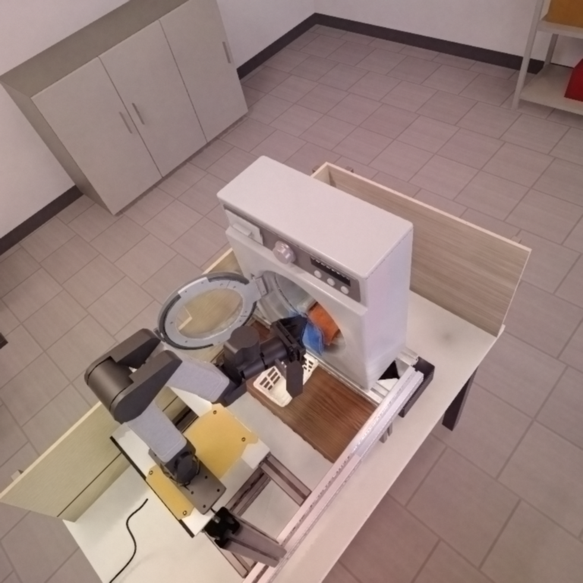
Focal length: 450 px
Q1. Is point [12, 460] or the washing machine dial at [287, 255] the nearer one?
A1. the washing machine dial at [287, 255]

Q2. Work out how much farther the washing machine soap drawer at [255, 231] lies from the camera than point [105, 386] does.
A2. approx. 22.7 cm

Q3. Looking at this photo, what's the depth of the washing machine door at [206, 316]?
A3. approx. 106.8 cm

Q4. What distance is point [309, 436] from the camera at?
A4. approx. 107.4 cm

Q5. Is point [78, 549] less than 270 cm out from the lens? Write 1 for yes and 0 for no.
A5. 1

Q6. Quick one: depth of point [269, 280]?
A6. approx. 109.1 cm

